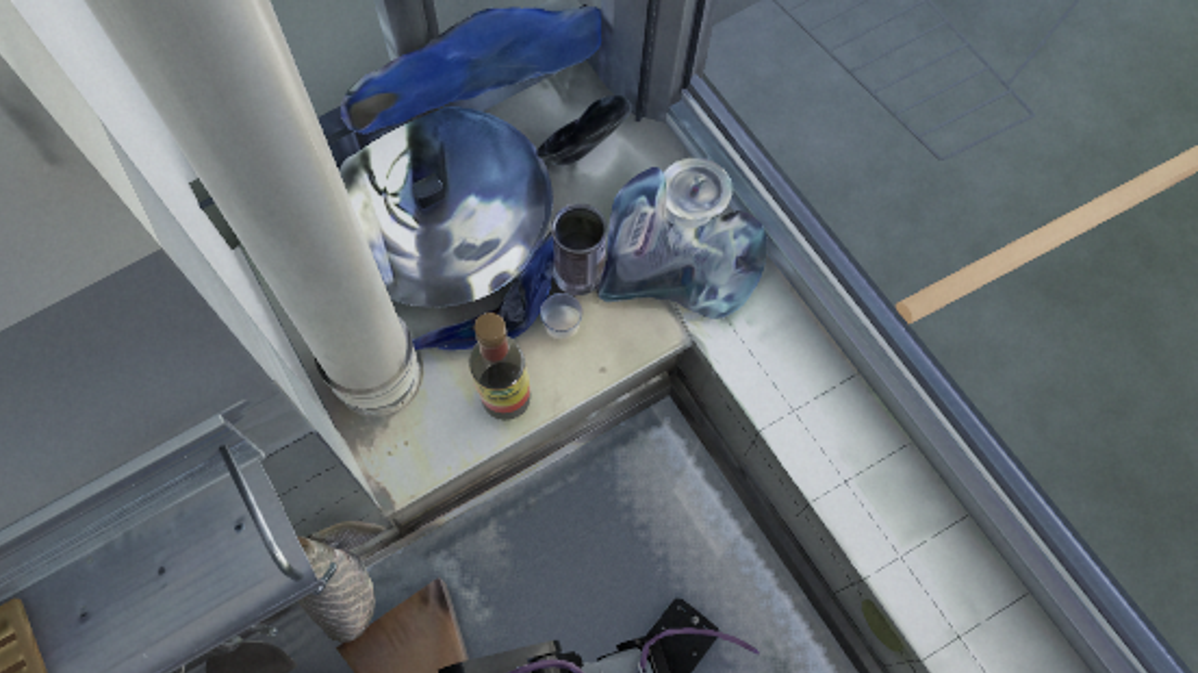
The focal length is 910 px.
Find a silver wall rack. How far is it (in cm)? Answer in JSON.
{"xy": [226, 554], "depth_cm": 72.6}
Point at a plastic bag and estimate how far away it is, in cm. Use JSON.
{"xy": [721, 263], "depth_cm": 111.7}
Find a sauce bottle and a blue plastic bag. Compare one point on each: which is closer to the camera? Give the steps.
Sauce bottle: pixel (506, 370), depth ~ 95.6 cm
Blue plastic bag: pixel (435, 81), depth ~ 111.5 cm
Compare the depths: 95.6 < 111.5
Closer: sauce bottle
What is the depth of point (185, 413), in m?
0.64
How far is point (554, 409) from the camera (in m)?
1.10
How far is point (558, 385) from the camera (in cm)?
111.4
